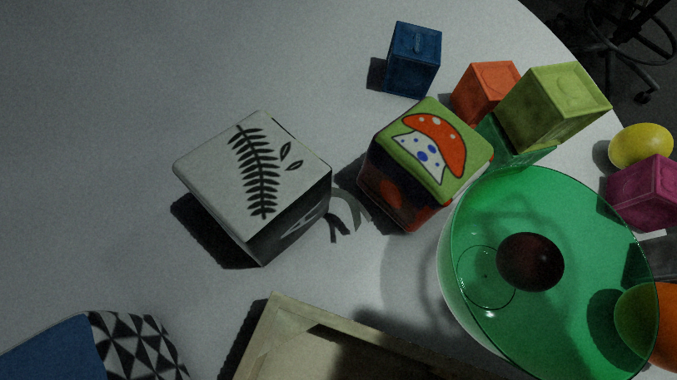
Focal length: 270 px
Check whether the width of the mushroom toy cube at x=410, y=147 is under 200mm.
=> yep
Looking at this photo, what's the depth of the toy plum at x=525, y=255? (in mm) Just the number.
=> 228
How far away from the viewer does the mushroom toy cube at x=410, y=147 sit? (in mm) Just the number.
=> 207
